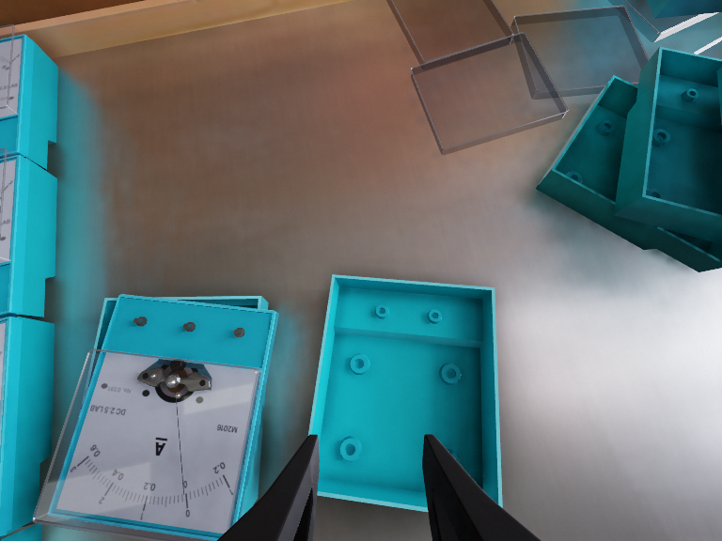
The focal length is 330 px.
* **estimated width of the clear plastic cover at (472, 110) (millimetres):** 96
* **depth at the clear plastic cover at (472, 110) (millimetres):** 244
